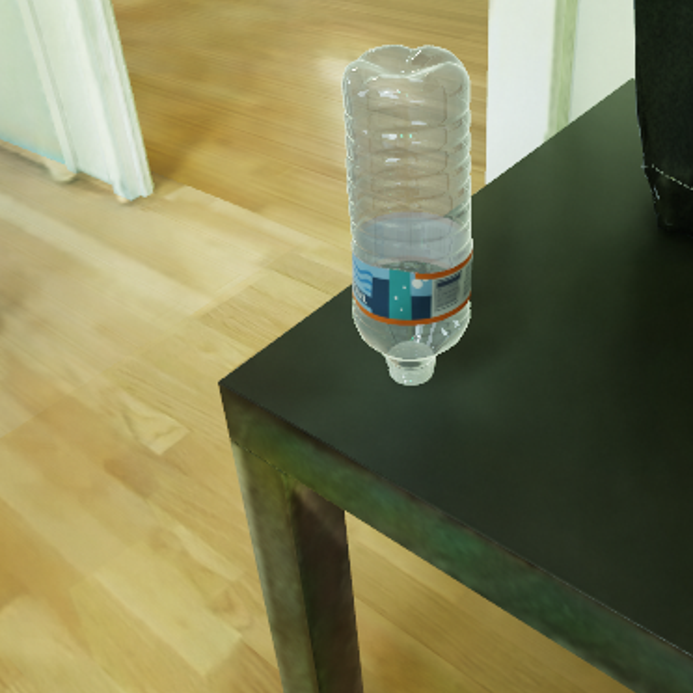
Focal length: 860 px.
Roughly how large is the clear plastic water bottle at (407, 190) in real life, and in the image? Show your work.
Real size ≈ 19.2 cm
Edge pixels: (404, 46), (412, 385)
Size in pixels = √((412 − 404)² + (385 − 46)²) = 339 px
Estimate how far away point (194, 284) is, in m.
1.430
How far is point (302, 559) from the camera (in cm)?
59.0
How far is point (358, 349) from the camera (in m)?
0.543
